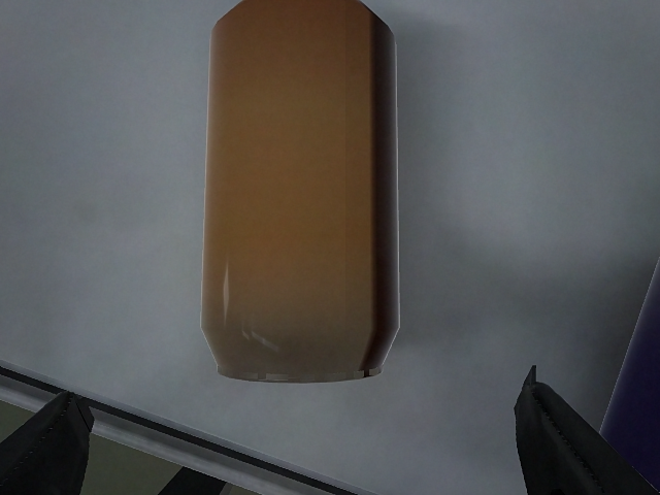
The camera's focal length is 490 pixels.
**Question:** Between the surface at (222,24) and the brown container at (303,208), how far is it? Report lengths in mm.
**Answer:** 67 mm

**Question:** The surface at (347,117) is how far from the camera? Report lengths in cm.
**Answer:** 14.1 cm

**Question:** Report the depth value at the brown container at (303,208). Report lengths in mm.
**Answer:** 135 mm

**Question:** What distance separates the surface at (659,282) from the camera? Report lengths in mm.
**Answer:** 174 mm

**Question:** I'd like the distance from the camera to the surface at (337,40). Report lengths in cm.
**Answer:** 14.3 cm

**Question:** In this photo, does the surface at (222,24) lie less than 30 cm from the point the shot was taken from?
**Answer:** yes

